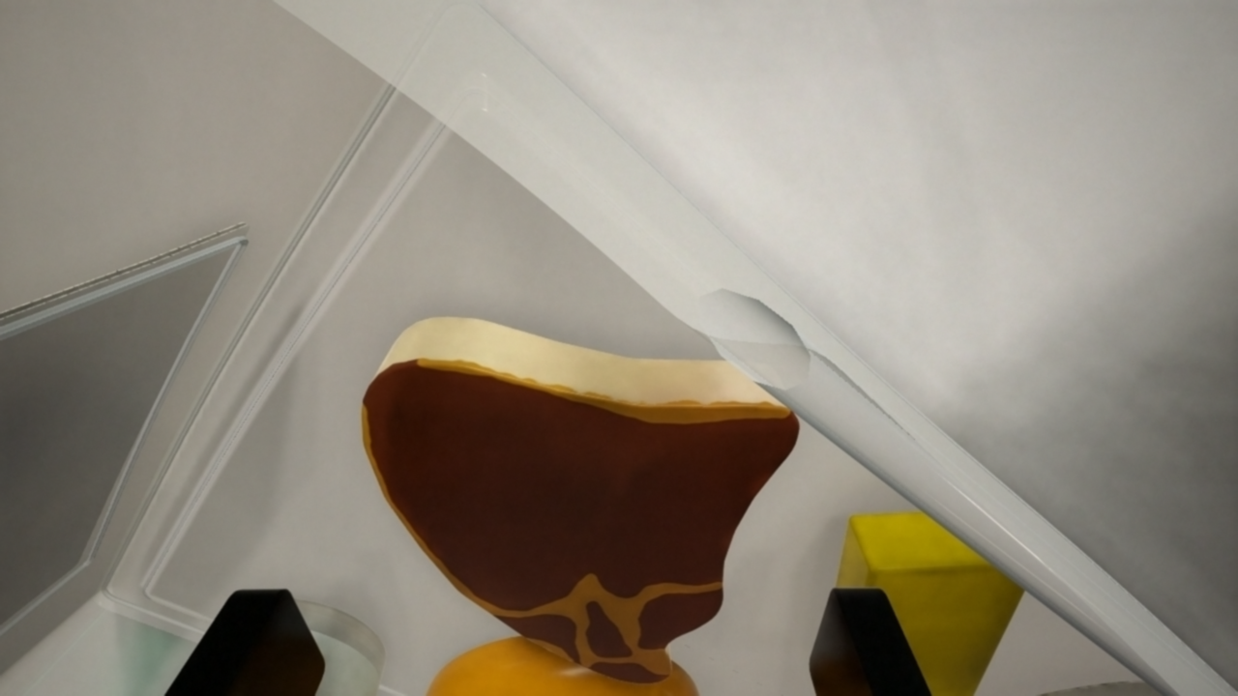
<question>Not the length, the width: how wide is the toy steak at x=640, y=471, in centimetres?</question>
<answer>6.4 centimetres.</answer>
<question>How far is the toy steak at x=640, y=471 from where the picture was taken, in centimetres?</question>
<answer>8.6 centimetres.</answer>
